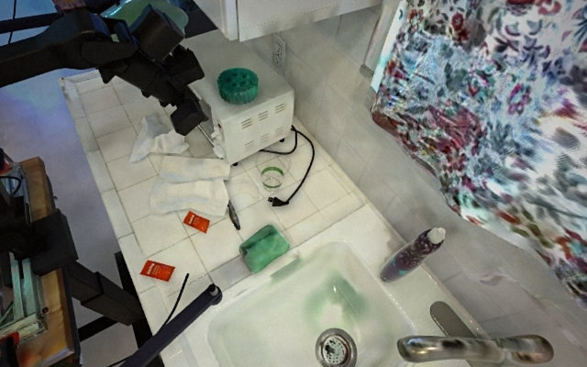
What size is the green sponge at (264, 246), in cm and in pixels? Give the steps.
Actual size ≈ 11.9 cm
Endpoints: (244, 262), (281, 234)
Size in pixels = √((281 - 244)² + (262 - 234)²) = 46 px
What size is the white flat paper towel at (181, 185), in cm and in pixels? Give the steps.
Actual size ≈ 19.6 cm
Endpoints: (156, 185), (225, 187)
Size in pixels = √((225 - 156)² + (187 - 185)²) = 69 px
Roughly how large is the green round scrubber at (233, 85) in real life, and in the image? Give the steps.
Actual size ≈ 10.2 cm
Endpoints: (218, 89), (258, 81)
Size in pixels = √((258 - 218)² + (89 - 81)²) = 41 px
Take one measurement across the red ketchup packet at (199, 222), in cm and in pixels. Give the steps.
Actual size ≈ 6.7 cm
Endpoints: (185, 216), (208, 227)
Size in pixels = √((208 - 185)² + (227 - 216)²) = 25 px
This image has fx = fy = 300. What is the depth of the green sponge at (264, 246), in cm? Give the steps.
Distance from the camera = focal length × actual size / size in pixels = 300 × 11.9 / 46 = 77.6 cm
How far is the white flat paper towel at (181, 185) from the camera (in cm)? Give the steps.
Distance from the camera = focal length × actual size / size in pixels = 300 × 19.6 / 69 = 85.2 cm
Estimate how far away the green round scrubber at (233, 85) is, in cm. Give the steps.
Distance from the camera = focal length × actual size / size in pixels = 300 × 10.2 / 41 = 74.6 cm
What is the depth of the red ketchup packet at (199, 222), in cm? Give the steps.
Distance from the camera = focal length × actual size / size in pixels = 300 × 6.7 / 25 = 80.4 cm
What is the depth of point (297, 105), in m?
0.967
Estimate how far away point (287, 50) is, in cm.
88.0
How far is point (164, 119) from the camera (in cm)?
96.8
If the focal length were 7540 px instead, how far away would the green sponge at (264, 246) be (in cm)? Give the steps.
Distance from the camera = focal length × actual size / size in pixels = 7540 × 11.9 / 46 = 1950.6 cm
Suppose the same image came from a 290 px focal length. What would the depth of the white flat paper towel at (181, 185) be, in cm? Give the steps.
Distance from the camera = focal length × actual size / size in pixels = 290 × 19.6 / 69 = 82.4 cm
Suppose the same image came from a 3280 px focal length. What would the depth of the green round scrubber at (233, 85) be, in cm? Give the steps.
Distance from the camera = focal length × actual size / size in pixels = 3280 × 10.2 / 41 = 816.0 cm
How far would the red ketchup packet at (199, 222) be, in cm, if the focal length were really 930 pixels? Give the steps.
Distance from the camera = focal length × actual size / size in pixels = 930 × 6.7 / 25 = 249.2 cm
